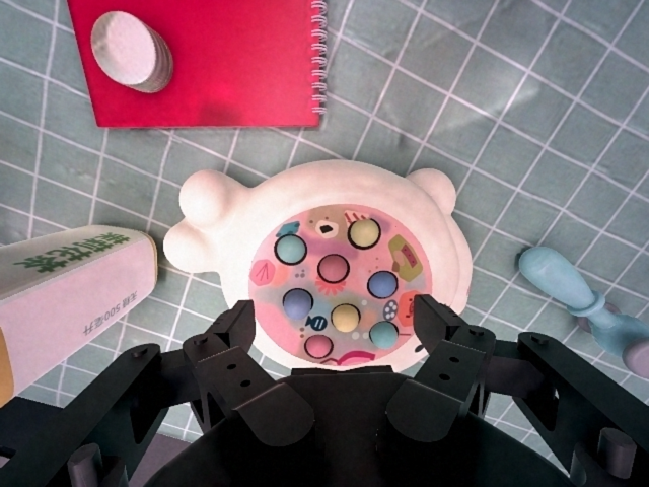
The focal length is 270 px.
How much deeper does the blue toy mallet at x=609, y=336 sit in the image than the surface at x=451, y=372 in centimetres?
16.0 cm

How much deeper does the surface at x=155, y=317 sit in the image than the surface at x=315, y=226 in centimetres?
7.8 cm

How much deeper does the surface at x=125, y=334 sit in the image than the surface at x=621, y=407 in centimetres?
21.1 cm

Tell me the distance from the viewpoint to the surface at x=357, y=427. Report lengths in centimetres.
6.0 cm

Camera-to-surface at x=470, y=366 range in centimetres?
7.1 cm

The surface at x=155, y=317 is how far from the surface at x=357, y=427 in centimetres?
27.6 cm

